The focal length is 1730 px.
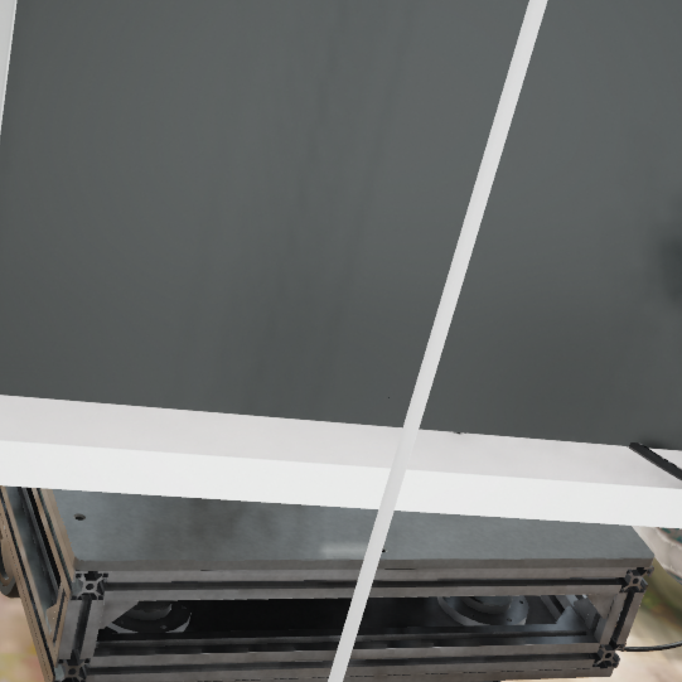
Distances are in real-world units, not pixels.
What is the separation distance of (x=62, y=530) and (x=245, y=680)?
0.21 meters

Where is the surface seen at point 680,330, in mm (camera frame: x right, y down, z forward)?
(175, -5, 892)

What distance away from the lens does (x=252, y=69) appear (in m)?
0.77

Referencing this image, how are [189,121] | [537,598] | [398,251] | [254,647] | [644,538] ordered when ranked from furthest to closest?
[644,538], [537,598], [254,647], [398,251], [189,121]

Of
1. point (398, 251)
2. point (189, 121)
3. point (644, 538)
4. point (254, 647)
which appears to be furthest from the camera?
point (644, 538)

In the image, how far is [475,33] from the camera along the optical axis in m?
0.78

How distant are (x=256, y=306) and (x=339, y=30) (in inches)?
5.53

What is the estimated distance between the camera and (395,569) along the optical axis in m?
1.46

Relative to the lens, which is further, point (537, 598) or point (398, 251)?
point (537, 598)

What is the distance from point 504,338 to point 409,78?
152mm

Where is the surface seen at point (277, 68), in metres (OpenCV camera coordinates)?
(-0.028, -0.122, 0.770)

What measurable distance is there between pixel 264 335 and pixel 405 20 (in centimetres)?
16.7

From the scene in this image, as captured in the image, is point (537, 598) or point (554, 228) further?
point (537, 598)

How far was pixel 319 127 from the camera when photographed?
788mm

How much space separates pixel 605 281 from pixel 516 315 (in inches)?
1.90

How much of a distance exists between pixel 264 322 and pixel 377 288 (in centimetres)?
5.7

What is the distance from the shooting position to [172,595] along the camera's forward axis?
4.563 feet

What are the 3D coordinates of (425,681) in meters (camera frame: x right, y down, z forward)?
(0.075, 0.301, 1.533)

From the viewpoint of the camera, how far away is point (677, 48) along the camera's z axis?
0.81 m

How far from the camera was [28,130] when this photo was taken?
756 millimetres

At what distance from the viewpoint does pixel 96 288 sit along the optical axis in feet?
2.63

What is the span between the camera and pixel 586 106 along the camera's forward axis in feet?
2.68

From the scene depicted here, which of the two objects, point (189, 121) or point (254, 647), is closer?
point (189, 121)
